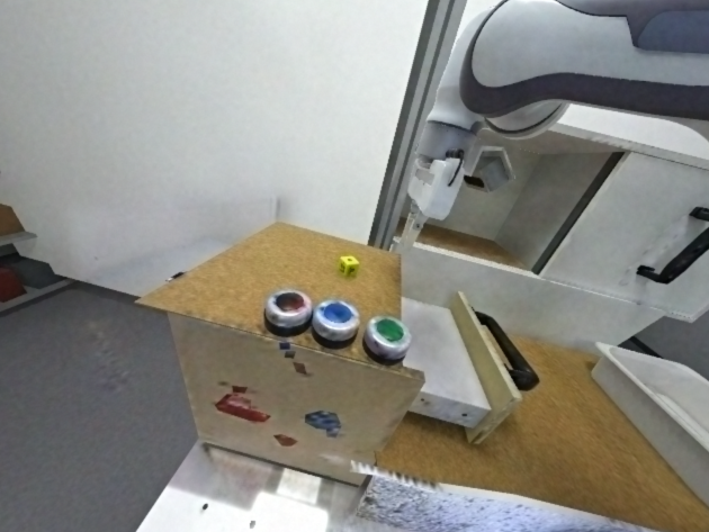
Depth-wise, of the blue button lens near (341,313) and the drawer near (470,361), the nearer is the blue button lens.
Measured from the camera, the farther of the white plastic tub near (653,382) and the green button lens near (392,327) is the white plastic tub.
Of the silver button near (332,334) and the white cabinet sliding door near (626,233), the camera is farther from the white cabinet sliding door.
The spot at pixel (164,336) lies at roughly 158.2 centimetres from the camera.
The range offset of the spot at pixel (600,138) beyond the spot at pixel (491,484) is 12.4 centimetres.
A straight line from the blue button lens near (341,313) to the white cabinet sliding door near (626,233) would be 84.0 centimetres long.
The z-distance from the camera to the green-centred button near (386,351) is 28.7 centimetres.
